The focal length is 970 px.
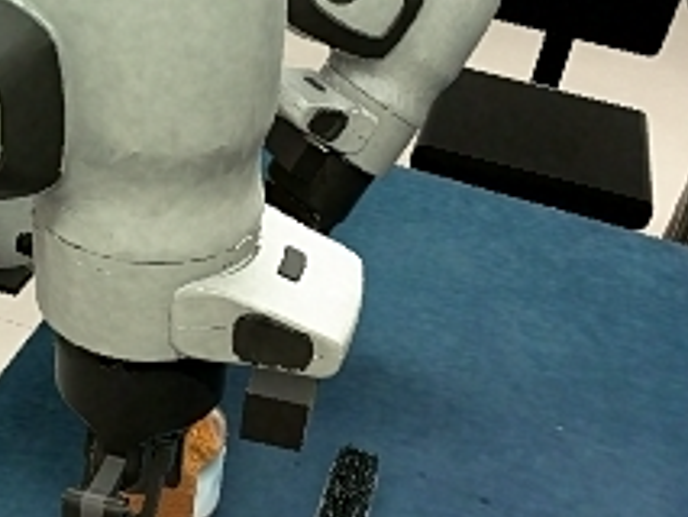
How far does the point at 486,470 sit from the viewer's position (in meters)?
0.776

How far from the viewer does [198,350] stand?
14.34 inches

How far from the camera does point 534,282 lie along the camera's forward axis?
102.0 cm

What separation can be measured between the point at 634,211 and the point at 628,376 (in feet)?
2.815

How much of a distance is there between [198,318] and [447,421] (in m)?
0.497

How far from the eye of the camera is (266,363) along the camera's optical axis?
1.209 ft

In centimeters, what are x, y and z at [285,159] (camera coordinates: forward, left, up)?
(69.5, 4.1, 6.7)

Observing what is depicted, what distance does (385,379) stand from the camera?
84.9 centimetres

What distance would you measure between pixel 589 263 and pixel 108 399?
0.777m

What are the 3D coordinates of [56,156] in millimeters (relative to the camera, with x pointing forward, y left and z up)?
(316, 92, 32)

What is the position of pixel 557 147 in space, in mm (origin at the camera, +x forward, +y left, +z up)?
(1842, -395, 201)

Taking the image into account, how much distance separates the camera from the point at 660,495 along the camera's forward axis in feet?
2.577

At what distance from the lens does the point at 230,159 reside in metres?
0.334

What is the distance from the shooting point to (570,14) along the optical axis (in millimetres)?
2020

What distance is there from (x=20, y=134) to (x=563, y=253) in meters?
0.848

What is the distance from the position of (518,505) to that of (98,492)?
17.65 inches

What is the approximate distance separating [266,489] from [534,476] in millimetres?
224

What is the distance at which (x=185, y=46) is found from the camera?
30.1 centimetres
